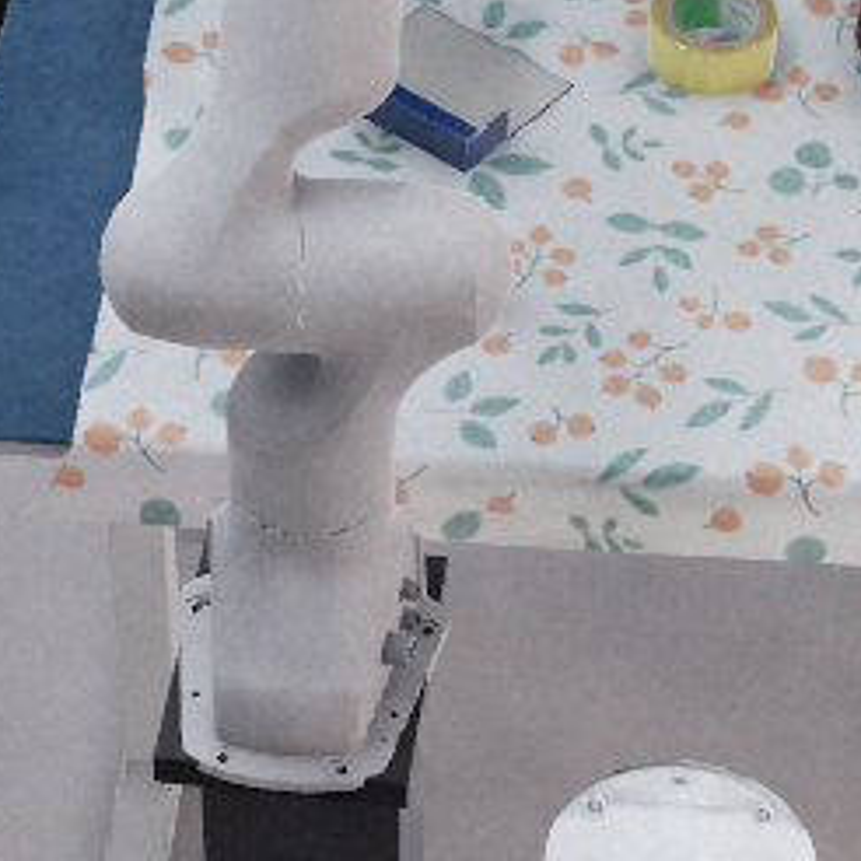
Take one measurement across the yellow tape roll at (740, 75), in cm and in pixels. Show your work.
Real size ≈ 10.4 cm
Edges: (647, 35), (777, 35)
Size in pixels = 777 − 647 = 130 px
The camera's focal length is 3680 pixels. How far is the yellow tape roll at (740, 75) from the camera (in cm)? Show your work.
Distance = focal length × real size ÷ size in pixels = 3680 × 10.4 ÷ 130 = 294.4 cm
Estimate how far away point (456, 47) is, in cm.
301.0
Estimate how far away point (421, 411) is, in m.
2.708
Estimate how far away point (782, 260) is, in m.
2.838
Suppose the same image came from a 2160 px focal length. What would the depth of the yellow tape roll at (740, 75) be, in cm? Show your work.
Distance = focal length × real size ÷ size in pixels = 2160 × 10.4 ÷ 130 = 172.8 cm
